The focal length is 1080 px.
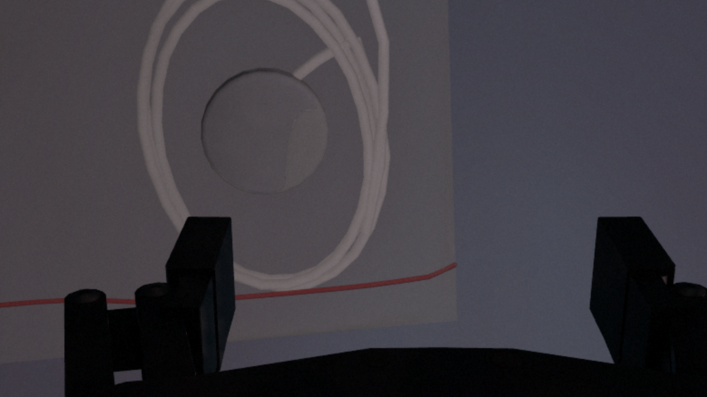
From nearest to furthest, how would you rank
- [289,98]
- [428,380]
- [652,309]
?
[428,380] → [652,309] → [289,98]

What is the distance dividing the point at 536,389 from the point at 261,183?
12.8cm

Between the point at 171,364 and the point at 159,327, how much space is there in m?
0.011

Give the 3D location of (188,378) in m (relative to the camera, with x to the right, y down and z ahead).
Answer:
(-0.020, 0.021, 0.128)

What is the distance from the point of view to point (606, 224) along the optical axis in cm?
18.0

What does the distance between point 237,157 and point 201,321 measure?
9.1 cm

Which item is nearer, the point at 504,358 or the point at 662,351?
the point at 504,358

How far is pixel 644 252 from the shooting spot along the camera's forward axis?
0.169 metres

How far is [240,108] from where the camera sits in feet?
0.783

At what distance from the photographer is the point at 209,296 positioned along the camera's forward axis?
161mm

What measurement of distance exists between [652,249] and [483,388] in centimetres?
5.6

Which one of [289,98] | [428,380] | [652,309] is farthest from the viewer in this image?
[289,98]

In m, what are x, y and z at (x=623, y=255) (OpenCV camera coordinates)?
(0.042, 0.009, 0.168)

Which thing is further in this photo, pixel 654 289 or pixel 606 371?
pixel 654 289

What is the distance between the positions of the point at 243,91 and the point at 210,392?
122 millimetres

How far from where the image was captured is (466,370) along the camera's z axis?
12.9 centimetres

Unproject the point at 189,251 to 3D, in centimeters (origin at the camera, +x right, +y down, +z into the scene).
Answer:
(-2.6, 0.8, 16.9)

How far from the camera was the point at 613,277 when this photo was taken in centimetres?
17.3

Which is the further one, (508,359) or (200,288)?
(200,288)

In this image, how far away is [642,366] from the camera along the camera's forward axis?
158mm

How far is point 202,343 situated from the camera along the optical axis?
6.12 inches

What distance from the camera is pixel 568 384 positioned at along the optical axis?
126 mm
